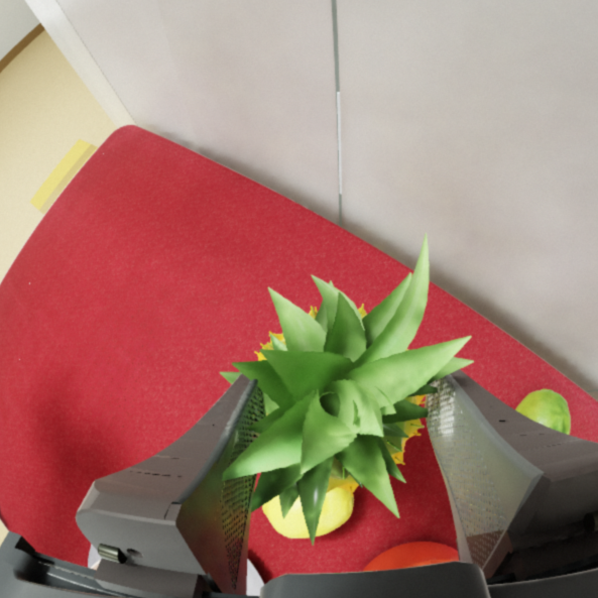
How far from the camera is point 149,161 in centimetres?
47.3

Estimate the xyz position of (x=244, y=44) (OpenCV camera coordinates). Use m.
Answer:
(-0.045, -0.209, 0.254)

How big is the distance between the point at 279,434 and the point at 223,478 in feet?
0.074

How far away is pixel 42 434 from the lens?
0.375m

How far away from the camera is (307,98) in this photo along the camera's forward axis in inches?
11.09

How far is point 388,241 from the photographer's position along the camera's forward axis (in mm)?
424

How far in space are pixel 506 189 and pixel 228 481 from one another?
0.845ft

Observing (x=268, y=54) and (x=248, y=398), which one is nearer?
(x=248, y=398)

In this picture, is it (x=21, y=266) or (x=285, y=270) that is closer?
(x=285, y=270)

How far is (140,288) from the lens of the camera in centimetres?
41.4

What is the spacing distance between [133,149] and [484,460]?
0.568 m

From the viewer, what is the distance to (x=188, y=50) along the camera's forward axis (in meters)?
0.293

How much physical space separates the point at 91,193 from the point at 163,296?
8.83 inches

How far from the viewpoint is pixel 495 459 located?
63mm

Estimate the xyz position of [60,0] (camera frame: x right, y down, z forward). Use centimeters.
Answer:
(-30.0, -38.3, 29.4)

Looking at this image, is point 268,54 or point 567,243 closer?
point 567,243

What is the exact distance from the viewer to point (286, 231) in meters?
0.414
